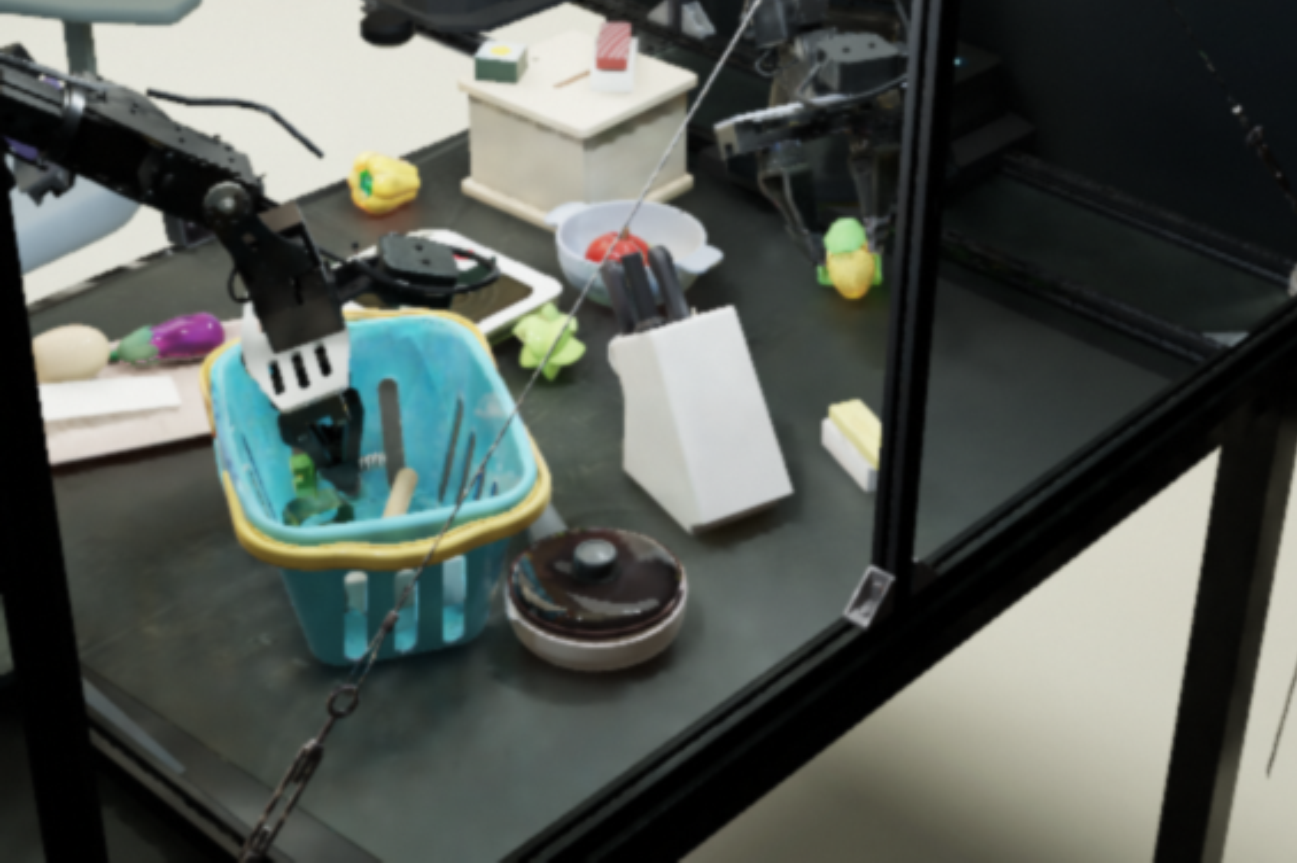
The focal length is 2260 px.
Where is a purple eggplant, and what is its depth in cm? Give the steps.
Pixel: (180, 333)
Edges: (117, 347), (224, 331)
Apparent size = √((224 - 117)² + (347 - 331)²) = 108 px
True size ≈ 8.0 cm
Depth = focal length · true size / apparent size = 2260 · 8.0 / 108 = 167.4 cm
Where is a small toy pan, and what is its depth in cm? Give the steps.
Pixel: (549, 579)
Edges: (507, 584), (683, 584)
Apparent size = 683 - 507 = 176 px
True size ≈ 11.2 cm
Depth = focal length · true size / apparent size = 2260 · 11.2 / 176 = 143.8 cm
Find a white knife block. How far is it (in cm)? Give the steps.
Pixel: (721, 453)
Edges: (661, 328), (722, 523)
Apparent size = √((722 - 661)² + (523 - 328)²) = 204 px
True size ≈ 13.9 cm
Depth = focal length · true size / apparent size = 2260 · 13.9 / 204 = 154.0 cm
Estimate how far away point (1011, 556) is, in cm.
155.9
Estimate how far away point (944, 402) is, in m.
1.72
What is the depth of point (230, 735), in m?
1.37
